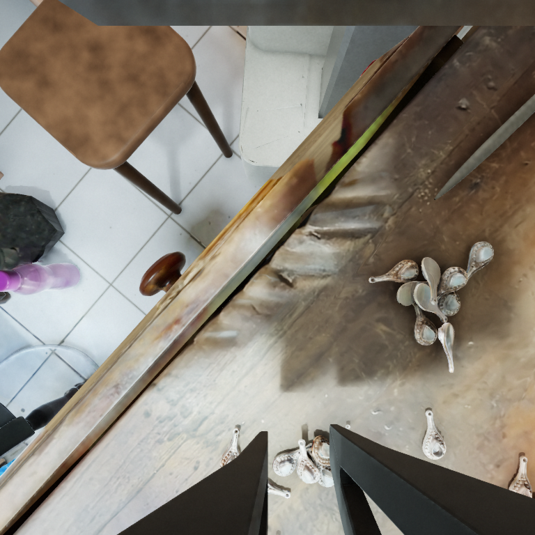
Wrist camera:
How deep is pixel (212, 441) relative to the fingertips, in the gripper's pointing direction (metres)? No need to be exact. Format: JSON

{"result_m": 0.03}

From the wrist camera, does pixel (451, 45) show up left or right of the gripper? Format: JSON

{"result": "right"}

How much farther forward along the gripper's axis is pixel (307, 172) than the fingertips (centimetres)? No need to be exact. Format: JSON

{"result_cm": 7}

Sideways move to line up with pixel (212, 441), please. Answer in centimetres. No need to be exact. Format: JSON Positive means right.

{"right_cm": -4}

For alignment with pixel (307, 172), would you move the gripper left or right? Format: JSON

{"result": "right"}

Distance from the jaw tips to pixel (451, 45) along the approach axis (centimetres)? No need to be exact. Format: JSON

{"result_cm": 8}

